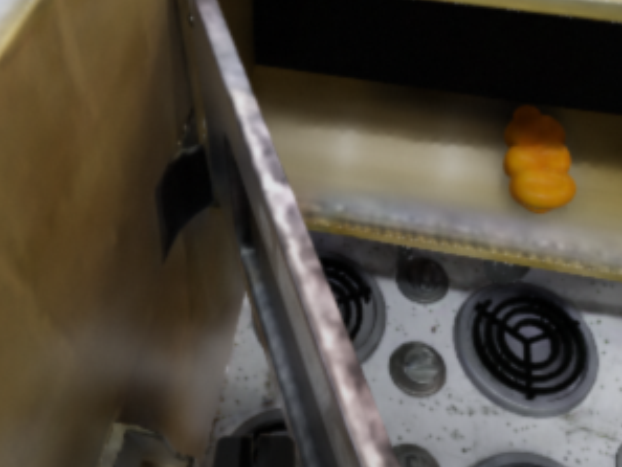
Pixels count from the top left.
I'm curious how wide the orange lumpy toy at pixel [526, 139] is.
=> roughly 0.041m
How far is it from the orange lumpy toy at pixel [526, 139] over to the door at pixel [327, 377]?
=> roughly 0.282m
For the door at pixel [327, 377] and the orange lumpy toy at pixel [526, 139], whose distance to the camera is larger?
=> the orange lumpy toy
